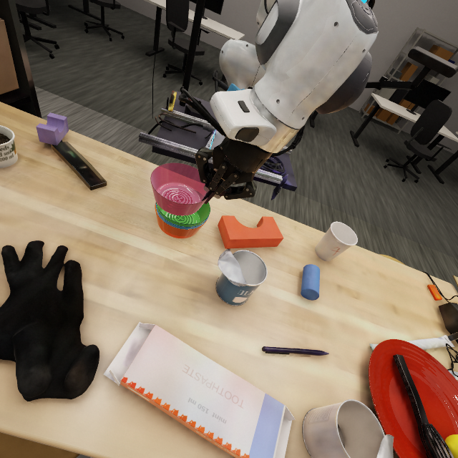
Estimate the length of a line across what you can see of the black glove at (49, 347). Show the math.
Actual size ≈ 20.3 cm
Edge pixels: (49, 260), (49, 398)
Size in pixels = 398 - 260 = 138 px
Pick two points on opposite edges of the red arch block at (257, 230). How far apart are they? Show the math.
Actual size ≈ 15.7 cm
Edge pixels: (219, 232), (279, 230)
Size in pixels = √((279 - 219)² + (232 - 230)²) = 60 px
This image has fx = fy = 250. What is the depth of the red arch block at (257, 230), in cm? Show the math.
Depth = focal length · actual size / size in pixels = 250 · 15.7 / 60 = 65.4 cm
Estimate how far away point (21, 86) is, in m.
1.11
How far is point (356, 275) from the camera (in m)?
0.68
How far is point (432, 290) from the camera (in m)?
0.73
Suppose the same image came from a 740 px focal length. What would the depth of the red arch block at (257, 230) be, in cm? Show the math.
Depth = focal length · actual size / size in pixels = 740 · 15.7 / 60 = 193.6 cm
